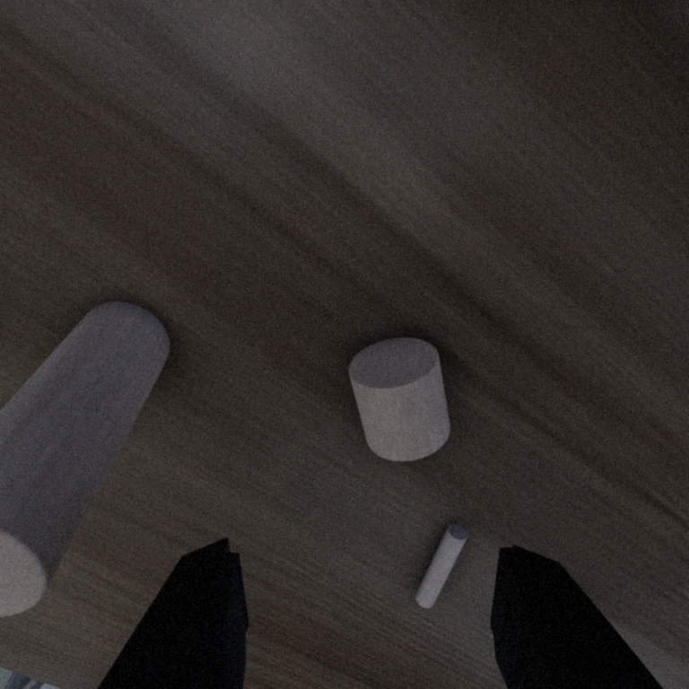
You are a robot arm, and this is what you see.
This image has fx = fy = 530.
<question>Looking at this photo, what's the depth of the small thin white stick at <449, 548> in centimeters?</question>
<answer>It's roughly 22.5 centimetres from the lens.</answer>
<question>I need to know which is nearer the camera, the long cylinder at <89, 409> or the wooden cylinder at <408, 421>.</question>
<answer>That's the long cylinder.</answer>
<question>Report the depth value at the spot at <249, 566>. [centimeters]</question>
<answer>About 24.2 centimetres from the camera.</answer>
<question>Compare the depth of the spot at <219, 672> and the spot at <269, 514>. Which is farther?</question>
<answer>The more distant is the spot at <269, 514>.</answer>
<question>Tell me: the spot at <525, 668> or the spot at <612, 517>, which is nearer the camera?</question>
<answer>The nearer one is the spot at <525, 668>.</answer>
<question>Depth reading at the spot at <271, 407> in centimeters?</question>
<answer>It's roughly 19.7 centimetres from the lens.</answer>
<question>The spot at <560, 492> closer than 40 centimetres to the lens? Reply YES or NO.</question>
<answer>YES</answer>
